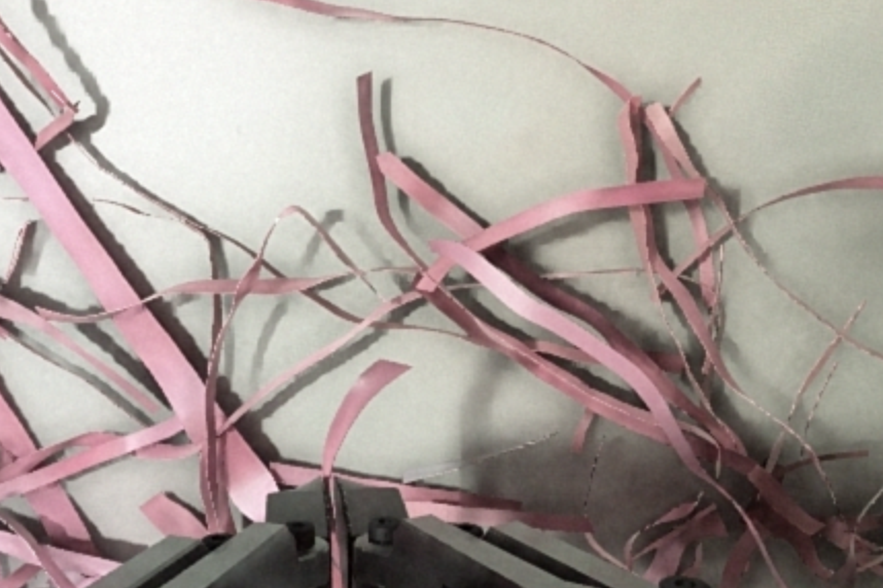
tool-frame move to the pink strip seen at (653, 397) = right 80 mm, up 18 mm and forward 8 mm
